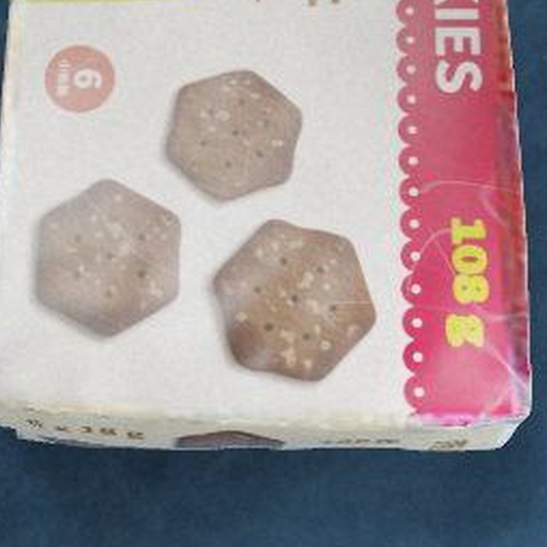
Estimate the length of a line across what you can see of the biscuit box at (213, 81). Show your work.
Real size: about 10.0 cm
Edges: (4, 81), (514, 81)
Size in pixels = 514 - 4 = 510 px
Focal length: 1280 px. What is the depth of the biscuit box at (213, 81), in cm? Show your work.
Depth = focal length * real size / size in pixels = 1280 * 10.0 / 510 = 25.1 cm
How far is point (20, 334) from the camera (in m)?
0.233
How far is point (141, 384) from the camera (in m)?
0.231
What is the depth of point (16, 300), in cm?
23.6
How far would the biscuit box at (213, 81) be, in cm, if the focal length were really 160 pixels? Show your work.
Depth = focal length * real size / size in pixels = 160 * 10.0 / 510 = 3.1 cm
